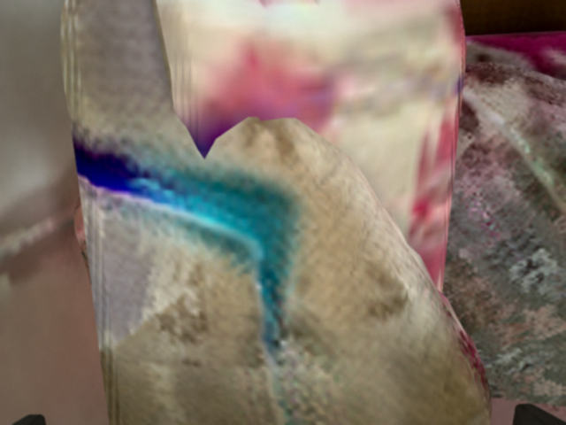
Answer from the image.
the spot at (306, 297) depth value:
96 millimetres.
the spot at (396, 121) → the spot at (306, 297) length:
41 millimetres.
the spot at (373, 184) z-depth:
115 millimetres.
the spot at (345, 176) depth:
105 millimetres.
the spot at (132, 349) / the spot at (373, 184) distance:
57 millimetres.
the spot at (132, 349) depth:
107 millimetres.
